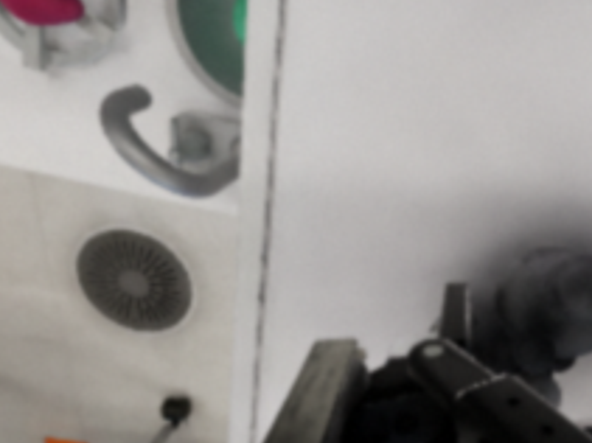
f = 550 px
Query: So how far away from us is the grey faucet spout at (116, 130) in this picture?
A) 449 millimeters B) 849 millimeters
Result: A
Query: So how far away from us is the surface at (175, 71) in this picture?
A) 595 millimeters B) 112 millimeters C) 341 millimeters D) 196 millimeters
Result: A
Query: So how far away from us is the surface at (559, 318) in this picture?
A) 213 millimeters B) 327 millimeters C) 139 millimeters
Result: C
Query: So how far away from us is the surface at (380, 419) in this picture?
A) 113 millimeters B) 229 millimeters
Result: A
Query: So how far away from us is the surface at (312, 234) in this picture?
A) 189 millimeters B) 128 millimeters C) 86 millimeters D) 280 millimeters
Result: A
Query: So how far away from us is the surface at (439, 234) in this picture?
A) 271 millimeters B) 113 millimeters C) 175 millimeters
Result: C
